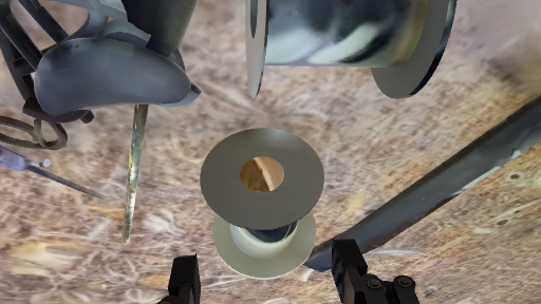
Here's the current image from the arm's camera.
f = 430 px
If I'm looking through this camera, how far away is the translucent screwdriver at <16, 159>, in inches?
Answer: about 7.5 inches
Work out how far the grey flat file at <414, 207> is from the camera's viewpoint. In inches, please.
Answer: about 10.3 inches
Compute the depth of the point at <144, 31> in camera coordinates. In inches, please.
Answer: about 5.1 inches
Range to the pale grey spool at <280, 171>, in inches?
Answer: about 7.5 inches
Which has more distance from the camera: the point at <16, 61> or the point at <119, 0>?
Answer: the point at <16, 61>
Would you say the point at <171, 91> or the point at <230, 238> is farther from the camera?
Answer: the point at <230, 238>
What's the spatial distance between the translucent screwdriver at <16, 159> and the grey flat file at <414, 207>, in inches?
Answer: about 8.4 inches
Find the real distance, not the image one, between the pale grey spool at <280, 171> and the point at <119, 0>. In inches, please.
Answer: about 3.8 inches
